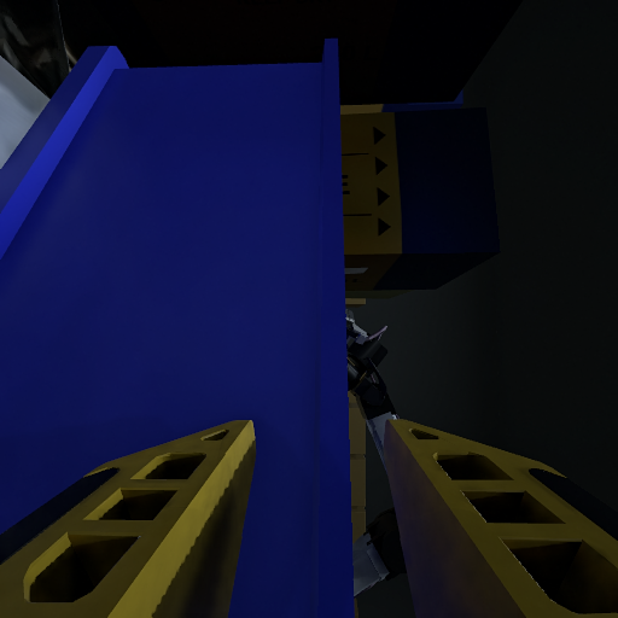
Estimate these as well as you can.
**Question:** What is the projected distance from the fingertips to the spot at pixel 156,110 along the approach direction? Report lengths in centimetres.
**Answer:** Roughly 20 centimetres.

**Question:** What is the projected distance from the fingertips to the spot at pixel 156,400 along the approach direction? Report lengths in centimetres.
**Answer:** Roughly 3 centimetres.

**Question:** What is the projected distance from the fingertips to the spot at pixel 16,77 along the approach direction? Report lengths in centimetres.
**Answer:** Roughly 17 centimetres.

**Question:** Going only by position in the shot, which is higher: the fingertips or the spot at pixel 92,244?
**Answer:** In the shot, the spot at pixel 92,244 appears higher than the fingertips.

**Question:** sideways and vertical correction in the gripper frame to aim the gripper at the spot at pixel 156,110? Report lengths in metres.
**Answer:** The sideways and vertical offset from the gripper's axis to the spot at pixel 156,110 is 0.13 metres to the left and 0.12 metres up.

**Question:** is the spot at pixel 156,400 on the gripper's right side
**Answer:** No

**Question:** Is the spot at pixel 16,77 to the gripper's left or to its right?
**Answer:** Left, as far as I can tell.

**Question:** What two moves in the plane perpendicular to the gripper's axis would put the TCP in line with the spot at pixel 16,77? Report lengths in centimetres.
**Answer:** Go 20 centimetres to the left and 14 centimetres up.

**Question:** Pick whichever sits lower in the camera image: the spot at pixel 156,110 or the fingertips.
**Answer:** In the camera image, the fingertips appear lower than the spot at pixel 156,110.

